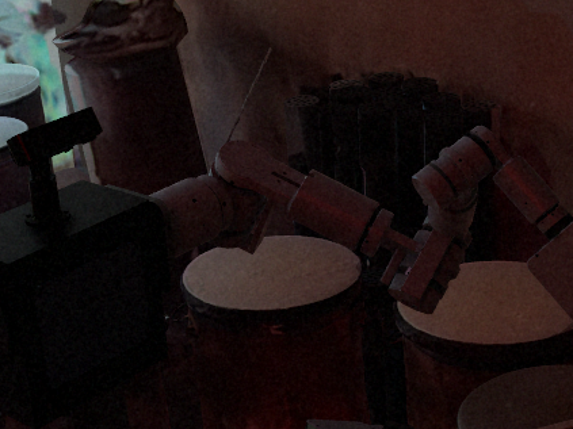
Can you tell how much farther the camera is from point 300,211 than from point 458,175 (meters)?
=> From the camera, point 300,211 is more distant than point 458,175 by 0.31 meters.
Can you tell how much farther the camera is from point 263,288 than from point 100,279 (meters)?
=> From the camera, point 263,288 is more distant than point 100,279 by 0.77 meters.
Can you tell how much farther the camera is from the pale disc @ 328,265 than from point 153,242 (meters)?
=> From the camera, the pale disc @ 328,265 is more distant than point 153,242 by 0.78 meters.
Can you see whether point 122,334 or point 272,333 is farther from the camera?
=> Comparing point 122,334 with point 272,333, the object at greater depth is point 272,333.
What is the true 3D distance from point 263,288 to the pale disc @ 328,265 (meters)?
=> As the crow flies, point 263,288 to the pale disc @ 328,265 is 0.17 meters.
